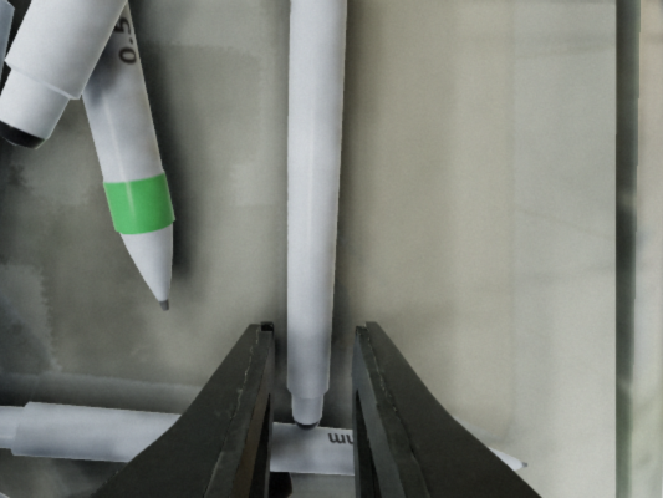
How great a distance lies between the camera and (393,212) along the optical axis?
103mm

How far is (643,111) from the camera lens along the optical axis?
0.368ft

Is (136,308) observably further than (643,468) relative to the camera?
No

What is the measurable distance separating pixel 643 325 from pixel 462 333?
0.193ft

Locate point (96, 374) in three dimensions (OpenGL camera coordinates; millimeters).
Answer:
(-48, -25, -93)

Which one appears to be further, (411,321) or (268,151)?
(411,321)

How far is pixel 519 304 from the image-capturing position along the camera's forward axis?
0.12 m

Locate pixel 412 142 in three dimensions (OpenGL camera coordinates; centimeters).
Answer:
(1.7, 2.3, -9.9)

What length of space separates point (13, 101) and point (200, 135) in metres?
0.03

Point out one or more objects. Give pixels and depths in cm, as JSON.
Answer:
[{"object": "white pen", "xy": [39, 62], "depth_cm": 5.8}, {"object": "white marker", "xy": [139, 214], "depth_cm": 7.7}]

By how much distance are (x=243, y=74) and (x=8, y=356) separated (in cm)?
6.9

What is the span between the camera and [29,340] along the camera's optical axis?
87 millimetres

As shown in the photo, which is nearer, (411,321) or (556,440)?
(411,321)

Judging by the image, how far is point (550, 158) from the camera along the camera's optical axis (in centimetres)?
11.2

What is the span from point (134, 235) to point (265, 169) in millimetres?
28

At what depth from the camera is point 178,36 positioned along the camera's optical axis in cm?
8.0

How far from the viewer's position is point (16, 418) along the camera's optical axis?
0.08 m

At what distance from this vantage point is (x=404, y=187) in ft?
0.34
